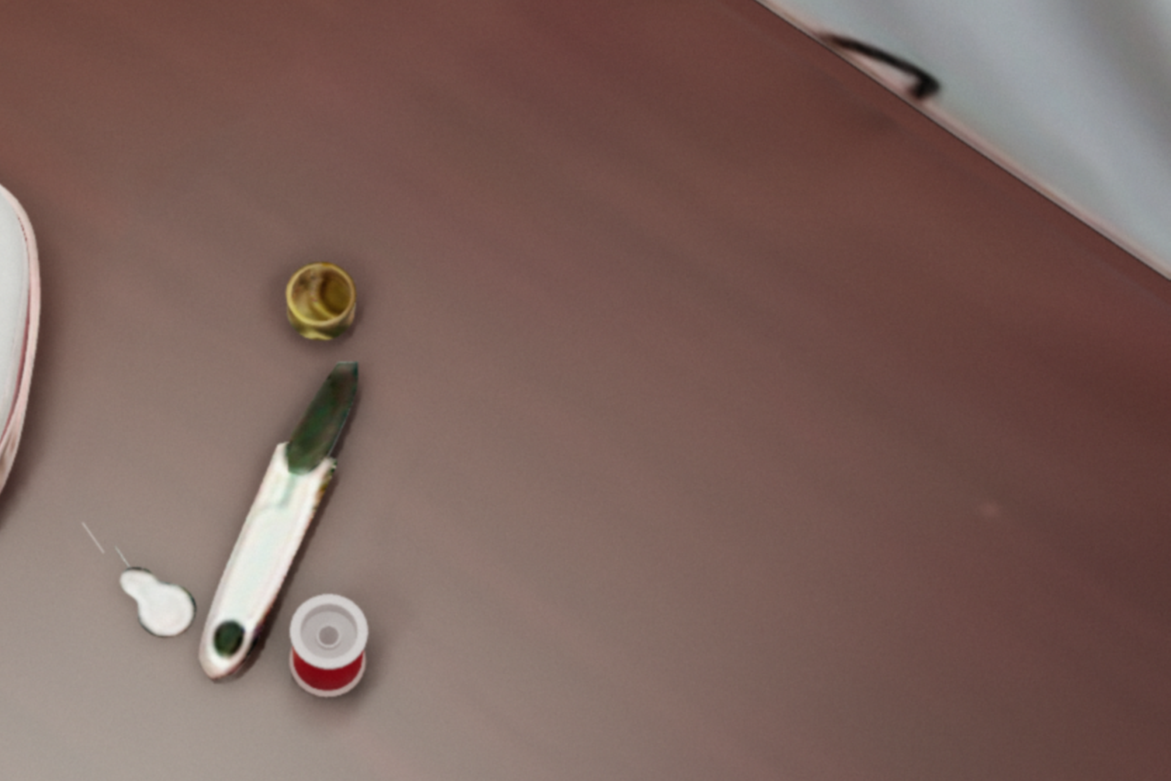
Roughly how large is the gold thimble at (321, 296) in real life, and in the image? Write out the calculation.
Actual span ≈ 2.4 cm
Endpoints: (321, 262), (321, 340)
Span in pixels = 340 - 262 = 78 px
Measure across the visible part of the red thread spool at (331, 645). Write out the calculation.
Actual span ≈ 2.1 cm
Endpoints: (292, 645), (365, 645)
Span in pixels = 365 - 292 = 73 px
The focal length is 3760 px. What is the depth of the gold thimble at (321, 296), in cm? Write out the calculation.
Distance from the camera = focal length × actual span / span in pixels = 3760 × 2.4 / 78 = 115.7 cm
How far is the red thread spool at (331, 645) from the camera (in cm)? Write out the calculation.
Distance from the camera = focal length × actual span / span in pixels = 3760 × 2.1 / 73 = 108.2 cm
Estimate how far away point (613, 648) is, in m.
1.122
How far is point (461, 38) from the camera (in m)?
1.198
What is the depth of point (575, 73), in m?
1.195
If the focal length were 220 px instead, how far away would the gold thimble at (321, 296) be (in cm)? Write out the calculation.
Distance from the camera = focal length × actual span / span in pixels = 220 × 2.4 / 78 = 6.8 cm
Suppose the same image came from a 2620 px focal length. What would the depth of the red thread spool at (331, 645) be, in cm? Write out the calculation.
Distance from the camera = focal length × actual span / span in pixels = 2620 × 2.1 / 73 = 75.4 cm
